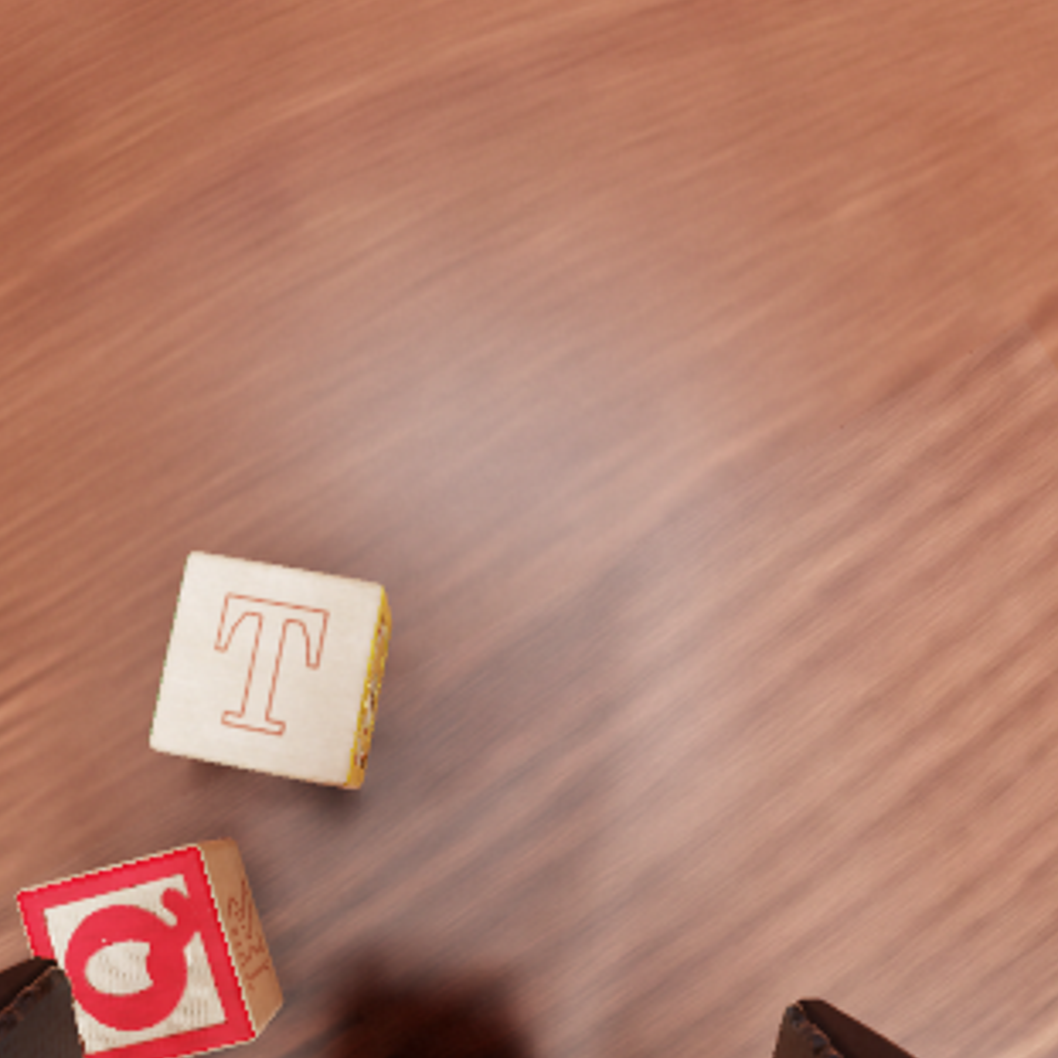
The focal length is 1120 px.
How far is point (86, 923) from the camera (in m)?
0.15
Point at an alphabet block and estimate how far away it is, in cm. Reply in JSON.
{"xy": [212, 984], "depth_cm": 15.1}
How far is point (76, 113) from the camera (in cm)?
21.1
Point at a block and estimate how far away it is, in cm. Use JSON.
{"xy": [290, 685], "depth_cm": 15.8}
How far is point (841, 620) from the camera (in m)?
0.19
